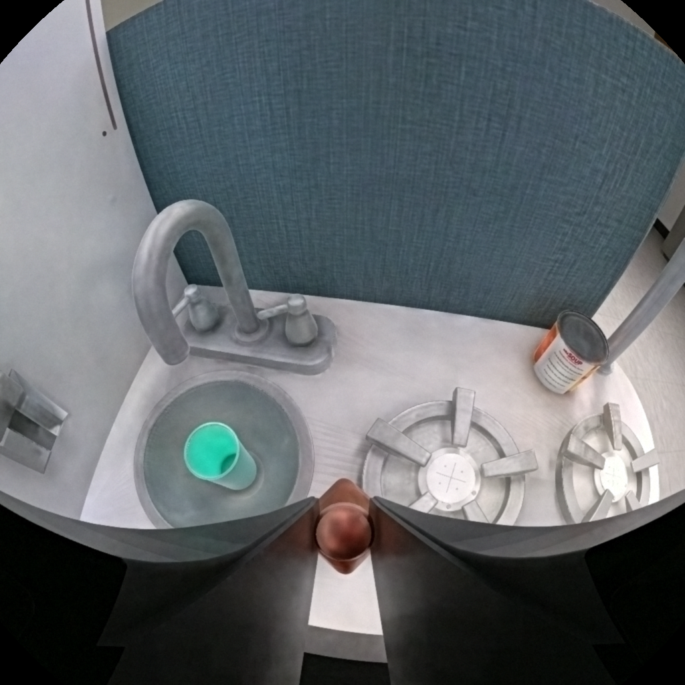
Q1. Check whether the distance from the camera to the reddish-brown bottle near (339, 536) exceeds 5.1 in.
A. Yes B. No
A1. B

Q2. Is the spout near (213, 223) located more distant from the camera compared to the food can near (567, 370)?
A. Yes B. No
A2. B

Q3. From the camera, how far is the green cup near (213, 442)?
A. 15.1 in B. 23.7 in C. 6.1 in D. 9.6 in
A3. D

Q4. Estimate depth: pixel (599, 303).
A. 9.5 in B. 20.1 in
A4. A

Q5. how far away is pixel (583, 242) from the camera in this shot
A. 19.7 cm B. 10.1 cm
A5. A

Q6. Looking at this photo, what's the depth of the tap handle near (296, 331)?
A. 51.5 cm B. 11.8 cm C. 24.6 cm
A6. C

